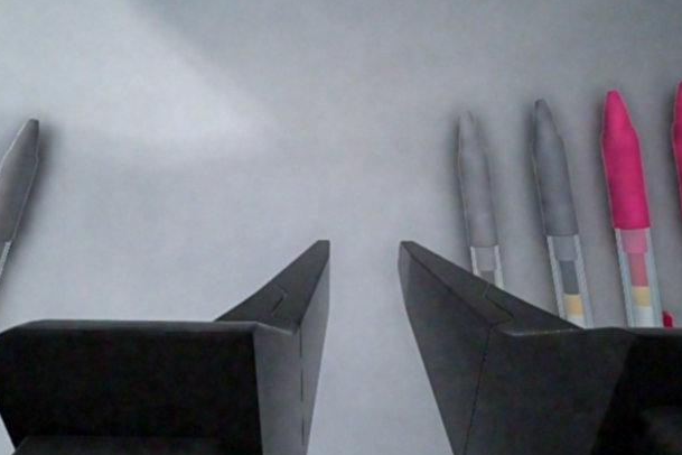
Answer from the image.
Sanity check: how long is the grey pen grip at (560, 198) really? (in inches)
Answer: ~2.3in
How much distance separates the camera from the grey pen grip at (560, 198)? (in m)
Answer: ~0.133m
